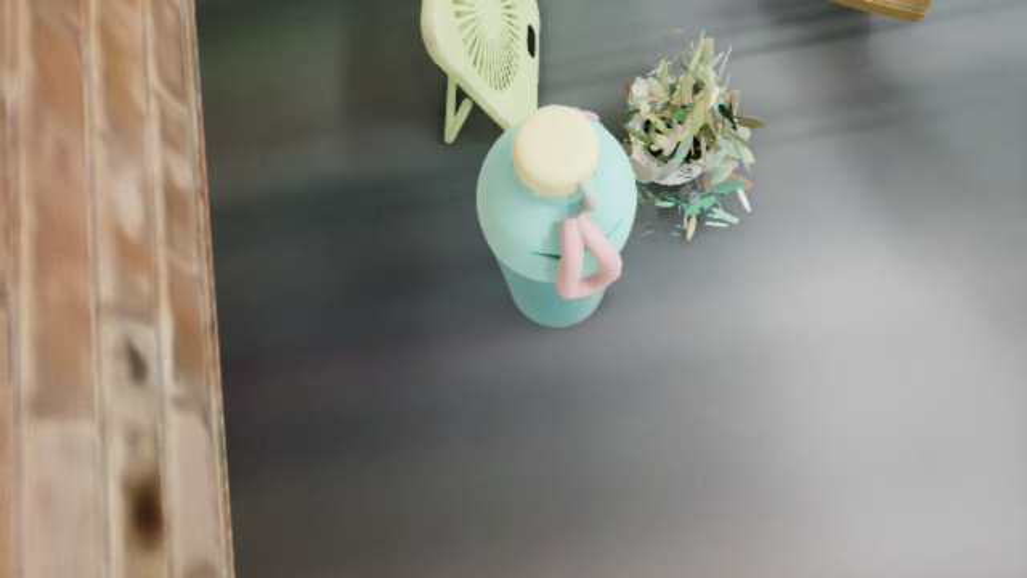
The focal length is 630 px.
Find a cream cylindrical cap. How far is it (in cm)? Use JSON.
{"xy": [546, 159], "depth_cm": 23.8}
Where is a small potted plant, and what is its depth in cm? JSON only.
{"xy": [679, 153], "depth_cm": 45.9}
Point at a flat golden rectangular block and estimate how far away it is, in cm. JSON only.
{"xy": [873, 5], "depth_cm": 47.6}
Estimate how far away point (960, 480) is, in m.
0.461
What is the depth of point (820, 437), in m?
0.473
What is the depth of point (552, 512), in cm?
47.7
